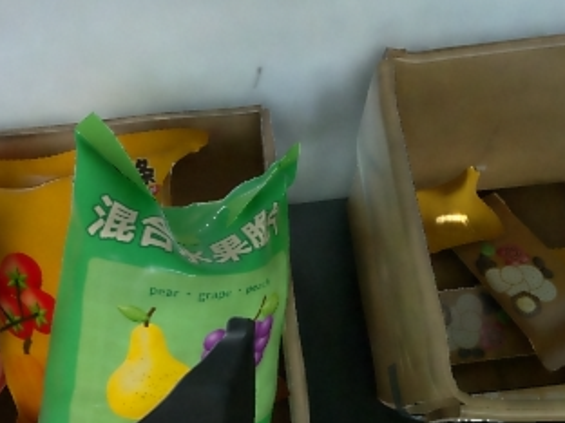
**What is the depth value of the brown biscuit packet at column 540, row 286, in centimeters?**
Approximately 33.8 centimeters

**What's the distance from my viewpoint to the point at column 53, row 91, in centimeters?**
Approximately 25.6 centimeters

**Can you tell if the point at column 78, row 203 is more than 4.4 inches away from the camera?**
Yes

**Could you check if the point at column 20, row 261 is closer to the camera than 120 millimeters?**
No

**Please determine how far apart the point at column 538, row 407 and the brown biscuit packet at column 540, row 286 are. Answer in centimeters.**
Approximately 17.7 centimeters

